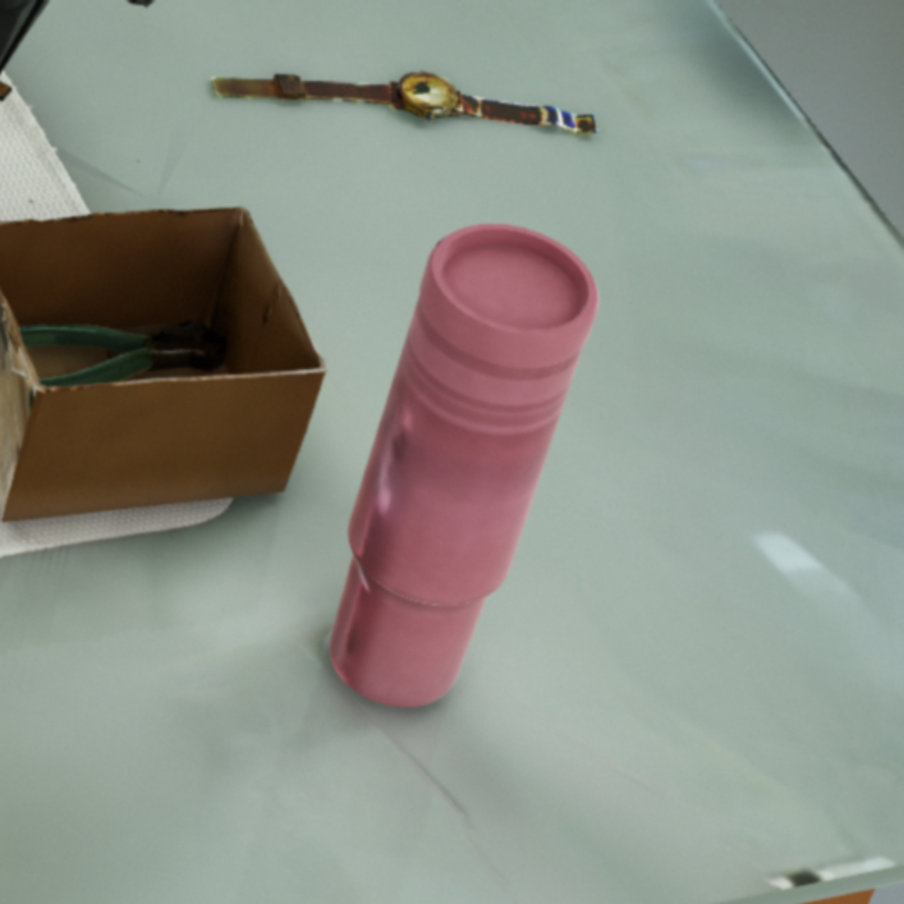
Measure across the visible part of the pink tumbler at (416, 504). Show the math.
Actual size: about 8.2 cm
Endpoints: (359, 486), (519, 537)
Size in the image = sqrt((519 - 359)^2 + (537 - 486)^2) = 168 px
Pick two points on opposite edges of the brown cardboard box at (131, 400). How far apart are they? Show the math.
Actual size: about 16.2 cm
Endpoints: (111, 212), (143, 507)
Size in the image = sqrt((143 - 111)^2 + (507 - 212)^2) = 297 px
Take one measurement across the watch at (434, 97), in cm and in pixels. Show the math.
Actual size: about 19.3 cm
Endpoints: (273, 78), (595, 117)
Size in the image = sqrt((595 - 273)^2 + (117 - 78)^2) = 324 px
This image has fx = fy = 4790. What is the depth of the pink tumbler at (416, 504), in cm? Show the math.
Depth = focal length * actual size / size in the image = 4790 * 8.2 / 168 = 233.8 cm
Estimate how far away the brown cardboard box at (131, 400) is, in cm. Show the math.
Depth = focal length * actual size / size in the image = 4790 * 16.2 / 297 = 261.3 cm
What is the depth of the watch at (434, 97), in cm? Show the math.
Depth = focal length * actual size / size in the image = 4790 * 19.3 / 324 = 285.3 cm
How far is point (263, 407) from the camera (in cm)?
246.3
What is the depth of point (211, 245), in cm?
256.0
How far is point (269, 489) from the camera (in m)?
2.51
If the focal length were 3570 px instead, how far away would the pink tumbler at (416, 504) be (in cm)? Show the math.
Depth = focal length * actual size / size in the image = 3570 * 8.2 / 168 = 174.2 cm
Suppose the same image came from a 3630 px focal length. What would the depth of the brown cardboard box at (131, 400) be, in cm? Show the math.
Depth = focal length * actual size / size in the image = 3630 * 16.2 / 297 = 198.0 cm
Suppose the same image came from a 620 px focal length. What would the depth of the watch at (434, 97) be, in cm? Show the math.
Depth = focal length * actual size / size in the image = 620 * 19.3 / 324 = 36.9 cm
